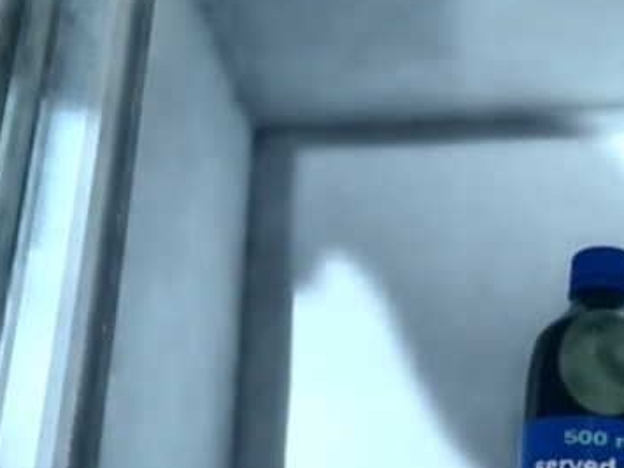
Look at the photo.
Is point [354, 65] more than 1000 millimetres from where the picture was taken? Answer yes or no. no
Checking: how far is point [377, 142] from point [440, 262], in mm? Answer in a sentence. My estimate is 81 millimetres.
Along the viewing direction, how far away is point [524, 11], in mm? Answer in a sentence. It's roughly 486 millimetres from the lens.
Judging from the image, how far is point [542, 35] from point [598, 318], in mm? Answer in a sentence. The distance is about 151 millimetres.
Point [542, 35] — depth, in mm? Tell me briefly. Maybe 499 millimetres.
